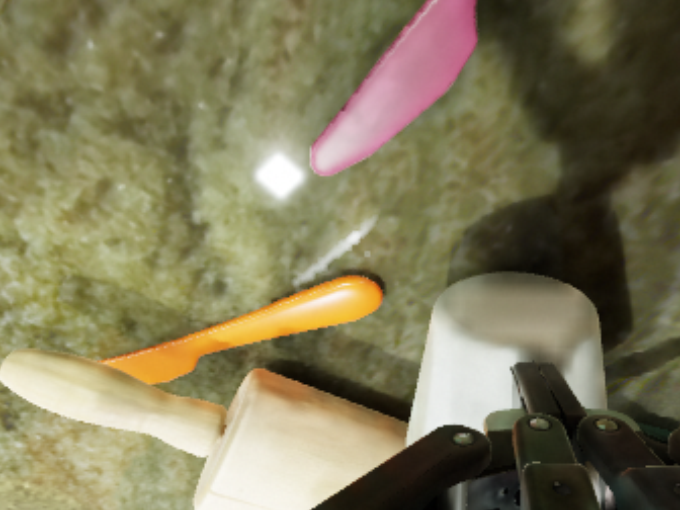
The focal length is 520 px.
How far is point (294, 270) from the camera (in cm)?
21.7
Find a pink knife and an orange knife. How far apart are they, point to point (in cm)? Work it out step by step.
Pink knife: at (391, 90), depth ≈ 17.1 cm
Orange knife: at (341, 294), depth ≈ 21.5 cm
Gap in the image plane ≈ 7.2 cm
Depth gap = 21.5 − 17.1 = 4.4 cm
Straight-line distance = √(gap in the image plane² + depth gap²) = √(7.2² + 4.4²) = 8.4 cm
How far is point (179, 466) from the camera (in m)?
0.297
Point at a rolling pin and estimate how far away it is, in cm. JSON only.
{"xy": [298, 426], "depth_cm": 21.5}
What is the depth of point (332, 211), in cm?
20.1
